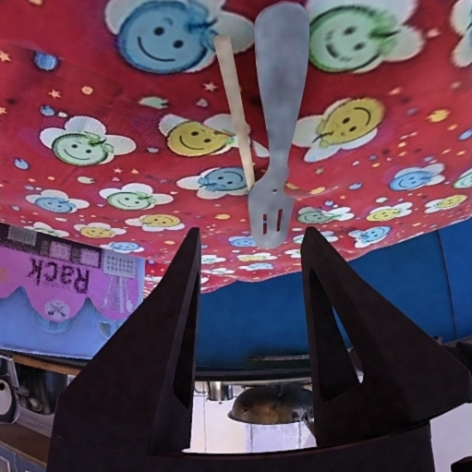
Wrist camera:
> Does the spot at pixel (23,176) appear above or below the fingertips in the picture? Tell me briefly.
The spot at pixel (23,176) appears above the fingertips in the picture.
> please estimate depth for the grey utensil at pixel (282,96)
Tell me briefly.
Roughly 9.2 centimeters from the viewpoint.
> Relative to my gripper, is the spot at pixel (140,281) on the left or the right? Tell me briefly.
Left, that's it.
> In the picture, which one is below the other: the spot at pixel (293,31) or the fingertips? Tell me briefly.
In the picture, the fingertips are below the spot at pixel (293,31).
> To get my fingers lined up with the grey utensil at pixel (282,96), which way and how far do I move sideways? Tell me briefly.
Just about 0.8 centimeters to the right.
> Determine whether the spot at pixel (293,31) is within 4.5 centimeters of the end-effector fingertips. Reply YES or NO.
NO
